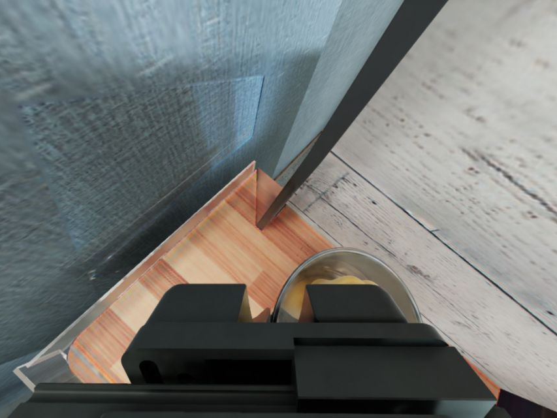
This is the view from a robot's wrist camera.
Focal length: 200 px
- Which one is more distant from the lens: the spot at pixel <378, 206> or the spot at pixel <45, 97>?
- For the spot at pixel <378, 206> versus the spot at pixel <45, 97>, the deeper object is the spot at pixel <378, 206>.
- Next, the distance between the spot at pixel <359, 140> and the spot at pixel <45, 97>. Answer in m.
- Measured in 3D, the distance from the spot at pixel <359, 140> to the spot at pixel <45, 97> is 0.175 meters.
- Along the optical axis, what's the offset from the spot at pixel <523, 30> to the spot at pixel <94, 243> in m?
- The spot at pixel <94, 243> is farther from the camera than the spot at pixel <523, 30> by 0.139 meters.
- distance from camera to the spot at pixel <477, 272> in m?
- The camera sees the spot at pixel <477, 272> at a depth of 0.143 meters.
- Would the spot at pixel <359, 140> be more than 0.19 meters from the camera in this shot?
- No.
- Please tell me the depth of the spot at pixel <147, 384> as seen from the camera. Answer in m.
- Looking through the camera, the spot at pixel <147, 384> is about 0.035 meters away.
- How far is the spot at pixel <378, 206> located from the spot at pixel <147, 384> in m?
- The distance of the spot at pixel <378, 206> from the spot at pixel <147, 384> is about 0.161 meters.
- How far apart, point to point, are the spot at pixel <477, 272> and the spot at pixel <94, 243> in m?
- In the real scene, the spot at pixel <477, 272> and the spot at pixel <94, 243> are separated by 0.338 meters, point to point.
